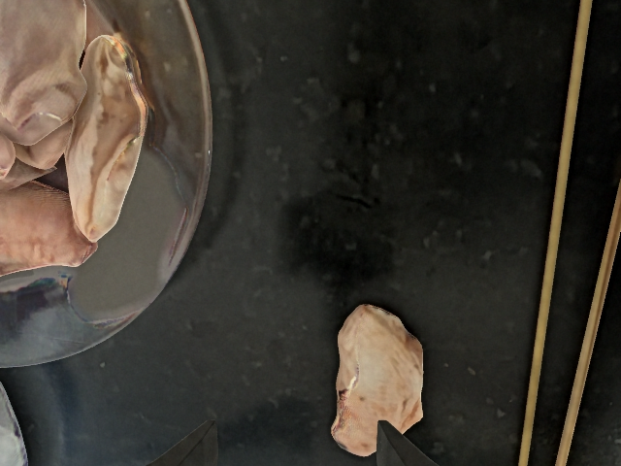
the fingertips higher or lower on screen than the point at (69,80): lower
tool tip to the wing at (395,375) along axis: 65 millimetres
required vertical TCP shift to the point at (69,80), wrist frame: 114 millimetres up
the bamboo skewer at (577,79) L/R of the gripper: right
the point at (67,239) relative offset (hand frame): 104 millimetres to the left; 48 millimetres up; 67 millimetres forward
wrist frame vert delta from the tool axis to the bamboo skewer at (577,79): 116 millimetres up
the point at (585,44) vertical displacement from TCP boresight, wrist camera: 129 millimetres up
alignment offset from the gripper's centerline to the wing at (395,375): 45 millimetres to the right; 18 millimetres down
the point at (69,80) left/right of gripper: left
